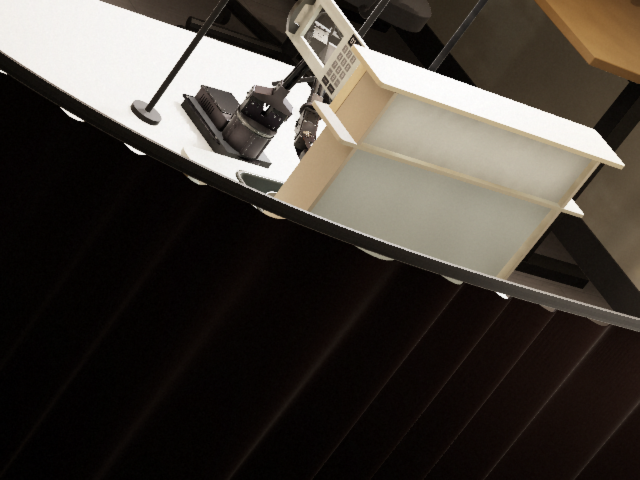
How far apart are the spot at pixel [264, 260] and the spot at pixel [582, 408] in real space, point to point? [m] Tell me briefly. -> 0.79 meters or so.
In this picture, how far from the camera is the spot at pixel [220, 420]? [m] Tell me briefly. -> I'd estimate 3.50 meters.
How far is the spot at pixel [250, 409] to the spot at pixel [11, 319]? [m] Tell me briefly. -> About 0.42 meters.
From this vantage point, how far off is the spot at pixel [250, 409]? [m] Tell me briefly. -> Around 3.49 meters.
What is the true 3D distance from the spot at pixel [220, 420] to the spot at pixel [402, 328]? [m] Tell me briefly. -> About 0.31 meters, straight-line.
